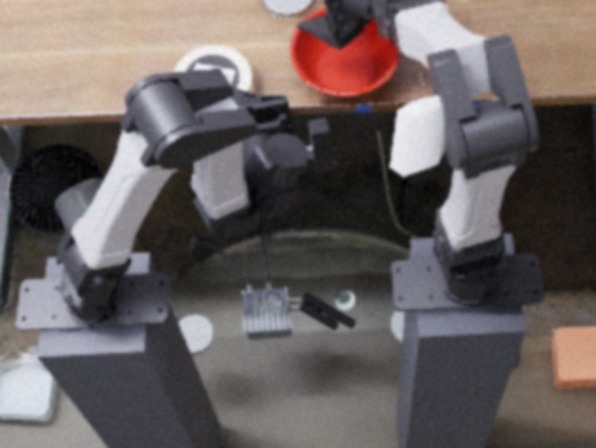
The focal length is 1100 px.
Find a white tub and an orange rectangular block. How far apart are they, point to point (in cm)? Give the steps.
White tub: at (27, 380), depth ≈ 229.6 cm
Orange rectangular block: at (593, 363), depth ≈ 223.7 cm
Gap across the image ≈ 117.0 cm
Depth gap = 229.6 − 223.7 = 5.9 cm
Distance = √(gap across the image² + depth gap²) = √(117.0² + 5.9²) = 117.1 cm
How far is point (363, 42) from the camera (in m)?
1.68
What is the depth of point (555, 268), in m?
2.41
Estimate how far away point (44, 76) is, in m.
1.67
